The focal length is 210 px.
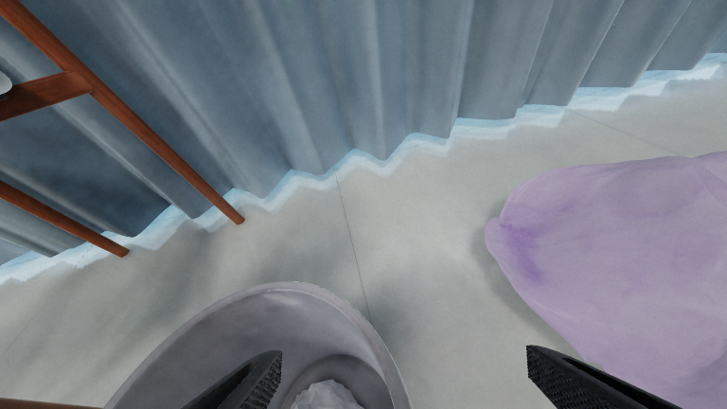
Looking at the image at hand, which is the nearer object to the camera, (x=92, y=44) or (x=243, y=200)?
(x=92, y=44)

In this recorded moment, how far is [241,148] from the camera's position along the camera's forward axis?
1.743 ft

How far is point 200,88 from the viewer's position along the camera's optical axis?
1.414 ft

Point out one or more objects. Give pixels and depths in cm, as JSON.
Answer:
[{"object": "white chair", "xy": [79, 84], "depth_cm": 32.4}]

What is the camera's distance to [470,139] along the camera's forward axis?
688 millimetres

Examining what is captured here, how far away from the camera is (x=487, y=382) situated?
0.298 m

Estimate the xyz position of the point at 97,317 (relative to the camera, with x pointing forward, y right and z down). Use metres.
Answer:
(0.486, -0.607, 0.259)

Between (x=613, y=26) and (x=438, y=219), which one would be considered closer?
(x=438, y=219)

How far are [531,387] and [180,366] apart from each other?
414 millimetres

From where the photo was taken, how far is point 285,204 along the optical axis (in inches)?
25.12

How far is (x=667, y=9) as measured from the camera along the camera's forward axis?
54.4 centimetres

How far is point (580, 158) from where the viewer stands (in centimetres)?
54.8

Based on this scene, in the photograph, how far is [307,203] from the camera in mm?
623

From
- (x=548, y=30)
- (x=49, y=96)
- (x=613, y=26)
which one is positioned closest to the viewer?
(x=49, y=96)

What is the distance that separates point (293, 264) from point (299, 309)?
0.286 meters

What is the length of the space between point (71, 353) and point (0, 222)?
40.4 cm

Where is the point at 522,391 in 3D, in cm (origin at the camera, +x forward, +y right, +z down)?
(28.6, 21.3, 25.1)

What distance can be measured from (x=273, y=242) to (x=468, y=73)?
0.722m
